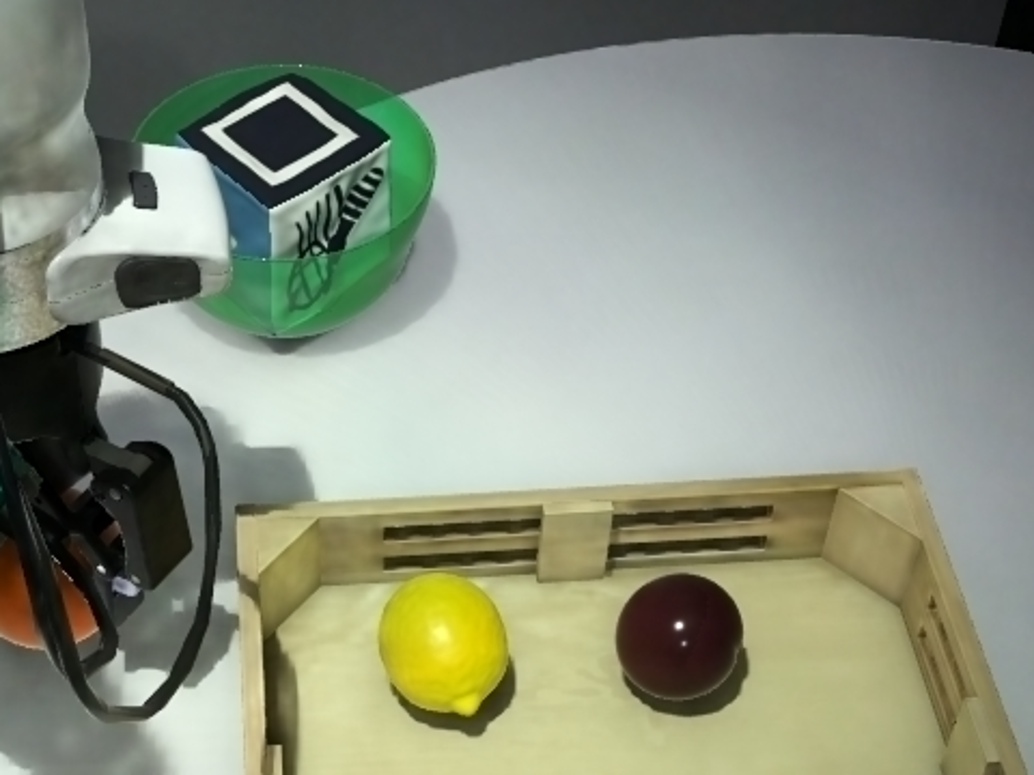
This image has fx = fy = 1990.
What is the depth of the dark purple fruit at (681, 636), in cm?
81.8
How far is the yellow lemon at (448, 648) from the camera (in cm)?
81.9
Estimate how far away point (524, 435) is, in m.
0.959
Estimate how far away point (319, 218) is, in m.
0.956
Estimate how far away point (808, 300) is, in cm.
102.5
